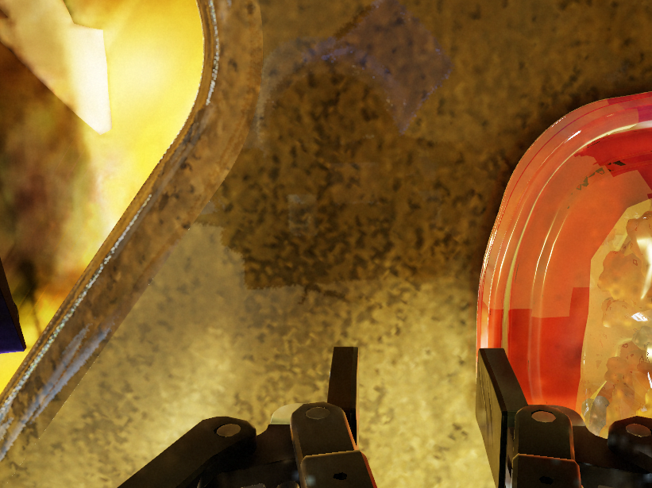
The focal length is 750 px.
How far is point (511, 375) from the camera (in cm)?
18.4
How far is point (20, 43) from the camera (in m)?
1.059
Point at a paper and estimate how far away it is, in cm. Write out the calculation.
Location: (74, 71)
Opposite edges: (35, 74), (82, 25)
Size in pixels = √((82 - 35)² + (74 - 25)²) = 68 px
True size ≈ 10.2 cm
Depth = focal length · true size / size in pixels = 750 · 10.2 / 68 = 112.5 cm
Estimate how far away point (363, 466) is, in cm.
13.3
